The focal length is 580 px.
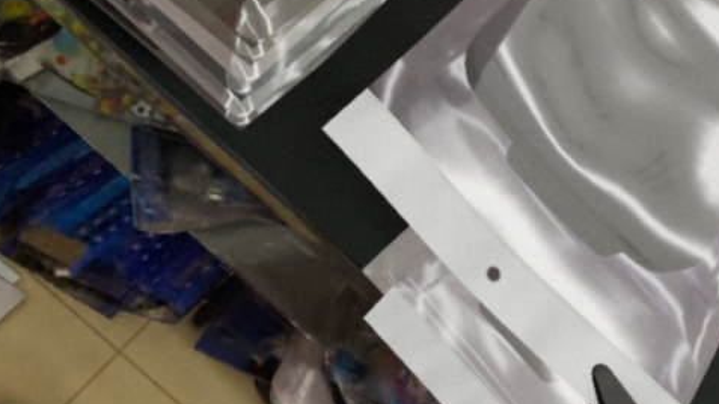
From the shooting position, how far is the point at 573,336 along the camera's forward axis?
0.222 meters

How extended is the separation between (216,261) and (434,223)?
1073 millimetres

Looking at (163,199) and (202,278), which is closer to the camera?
(163,199)

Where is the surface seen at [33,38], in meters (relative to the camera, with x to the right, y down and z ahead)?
(-0.482, -0.242, 0.879)

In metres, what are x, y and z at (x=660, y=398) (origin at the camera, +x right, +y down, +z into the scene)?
(0.118, 0.077, 0.222)

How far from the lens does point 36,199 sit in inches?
45.67

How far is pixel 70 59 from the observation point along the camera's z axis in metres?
0.883

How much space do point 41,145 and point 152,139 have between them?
44.2cm

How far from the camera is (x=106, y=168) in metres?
1.212

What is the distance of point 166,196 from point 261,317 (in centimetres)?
46.3

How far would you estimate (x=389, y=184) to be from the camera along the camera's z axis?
0.220 metres

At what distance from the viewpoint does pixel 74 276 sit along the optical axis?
3.798 feet

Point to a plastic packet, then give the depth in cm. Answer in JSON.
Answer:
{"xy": [659, 109], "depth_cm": 26.7}

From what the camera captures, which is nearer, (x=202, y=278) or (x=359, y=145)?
(x=359, y=145)

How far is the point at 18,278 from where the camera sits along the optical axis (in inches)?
48.85

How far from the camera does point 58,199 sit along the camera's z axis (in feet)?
3.843

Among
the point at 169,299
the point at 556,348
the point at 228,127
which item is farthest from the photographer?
the point at 169,299

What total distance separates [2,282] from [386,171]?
1.161 metres
